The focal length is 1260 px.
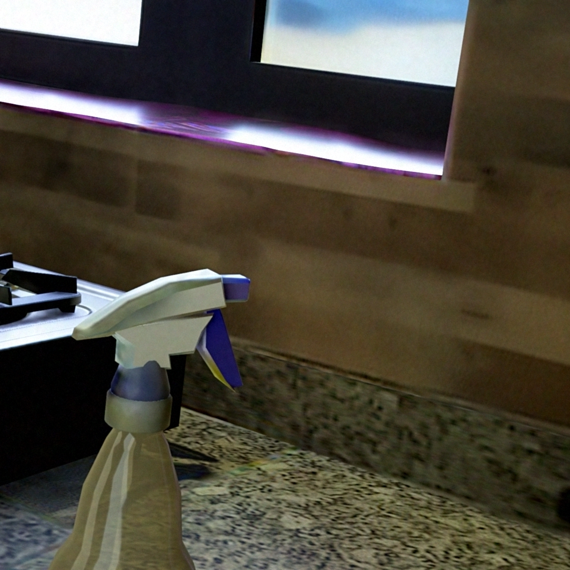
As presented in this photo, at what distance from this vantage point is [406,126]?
1277 mm

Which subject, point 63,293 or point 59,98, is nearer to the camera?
point 63,293

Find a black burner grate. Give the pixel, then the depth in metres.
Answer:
(48,286), 1.009 metres

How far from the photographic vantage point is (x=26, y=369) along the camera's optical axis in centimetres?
89.7

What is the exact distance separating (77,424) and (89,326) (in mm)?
349

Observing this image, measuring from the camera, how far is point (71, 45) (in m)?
1.509

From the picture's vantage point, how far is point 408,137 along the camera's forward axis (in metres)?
1.277

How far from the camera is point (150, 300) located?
63.4 cm

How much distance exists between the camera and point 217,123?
1.306 m

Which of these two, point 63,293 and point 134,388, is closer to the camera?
point 134,388

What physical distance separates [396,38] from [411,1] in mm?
40

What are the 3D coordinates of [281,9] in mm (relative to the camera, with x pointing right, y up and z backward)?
(-4, 299, -1367)

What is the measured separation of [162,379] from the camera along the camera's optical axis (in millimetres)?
646

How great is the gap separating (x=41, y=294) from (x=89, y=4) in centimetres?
61.3

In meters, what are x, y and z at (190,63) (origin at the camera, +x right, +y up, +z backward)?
(-0.106, 0.248, -1.416)

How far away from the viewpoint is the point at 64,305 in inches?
39.24

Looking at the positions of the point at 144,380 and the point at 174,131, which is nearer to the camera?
the point at 144,380

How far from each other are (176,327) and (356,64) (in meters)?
0.736
